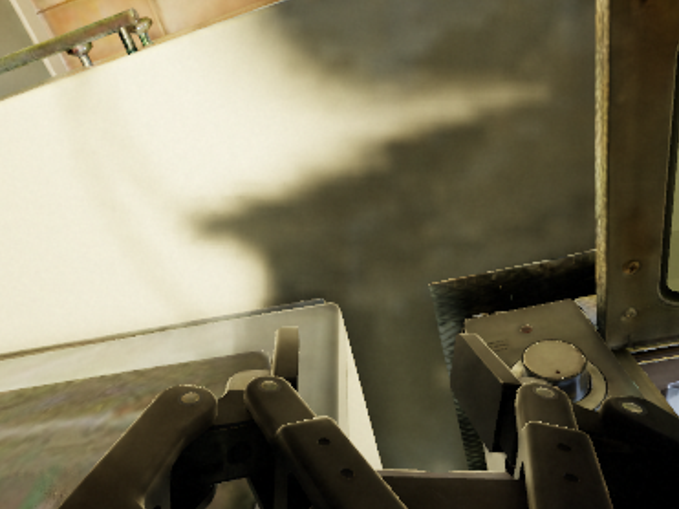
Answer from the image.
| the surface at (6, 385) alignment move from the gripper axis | 0.225 m left and 0.091 m down |
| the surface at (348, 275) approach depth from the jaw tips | 0.161 m |
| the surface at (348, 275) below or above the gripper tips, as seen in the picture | above |
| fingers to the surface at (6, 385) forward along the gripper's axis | 0.141 m |
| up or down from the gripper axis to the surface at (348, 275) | down |
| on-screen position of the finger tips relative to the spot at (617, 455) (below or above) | above |
